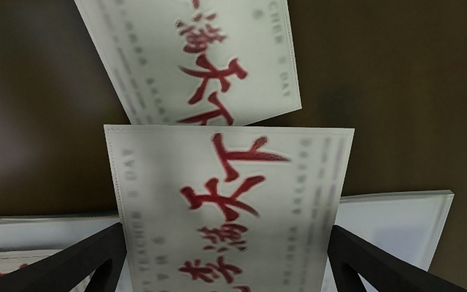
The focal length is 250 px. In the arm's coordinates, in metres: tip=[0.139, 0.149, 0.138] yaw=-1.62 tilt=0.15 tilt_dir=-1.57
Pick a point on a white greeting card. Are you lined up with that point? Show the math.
White greeting card: at (47, 252)
Going straight down, the gripper lands at: (218, 183)
Error right in the picture ≈ -0.098 m
Error up in the picture ≈ -0.032 m
Picture right, in the arm's axes = (cos(yaw), sin(yaw)) = (cos(-1.62), sin(-1.62)) = (-0.049, -0.999)
Picture up, in the arm's axes = (-sin(yaw), cos(yaw)) = (0.999, -0.049)
Move = error right × picture right + error up × picture up = -0.098 × (-0.049, -0.999) + (-0.032) × (0.999, -0.049) = (-0.027, 0.099) m
Goal = tip + move = (0.139, 0.149) + (-0.027, 0.099) = (0.112, 0.248) m
Length of the move = √((-0.027)² + 0.099²) = 0.103 m
Lined up (within 0.02 m)? 0.103 ≥ 0.02, so no
